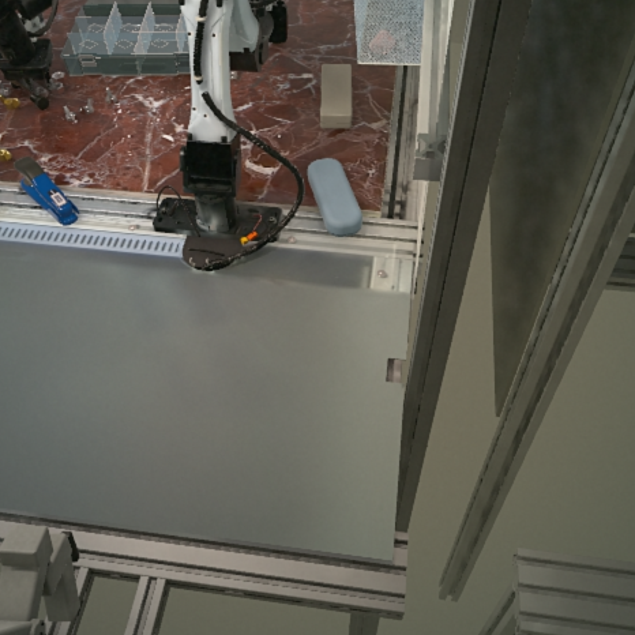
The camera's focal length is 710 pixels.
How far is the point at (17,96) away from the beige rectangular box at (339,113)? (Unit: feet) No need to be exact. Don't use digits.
two feet
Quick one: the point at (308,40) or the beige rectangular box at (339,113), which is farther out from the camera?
the point at (308,40)
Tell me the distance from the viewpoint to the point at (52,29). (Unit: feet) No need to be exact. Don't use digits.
five feet
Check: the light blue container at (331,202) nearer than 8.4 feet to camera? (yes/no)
yes
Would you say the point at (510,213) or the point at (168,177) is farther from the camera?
the point at (168,177)
